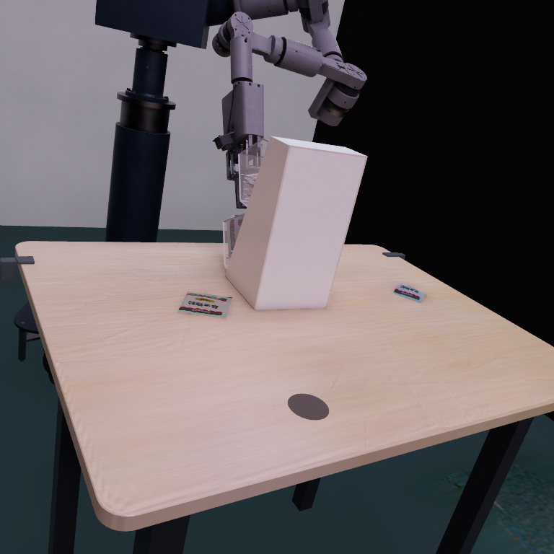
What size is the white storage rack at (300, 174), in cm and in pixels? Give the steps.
Actual size ~ 26.0 cm
Edge pixels: (271, 309), (316, 142)
Size in the image = sqrt((316 - 271)**2 + (309 - 142)**2) = 173 px
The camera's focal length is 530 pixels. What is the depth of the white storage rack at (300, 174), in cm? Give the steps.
Depth = focal length * actual size / size in the image = 530 * 26.0 / 173 = 79.7 cm
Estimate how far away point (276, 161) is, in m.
0.753
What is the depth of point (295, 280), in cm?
82.7
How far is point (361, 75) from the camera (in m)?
1.149
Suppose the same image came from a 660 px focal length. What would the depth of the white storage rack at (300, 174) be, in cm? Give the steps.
Depth = focal length * actual size / size in the image = 660 * 26.0 / 173 = 99.2 cm
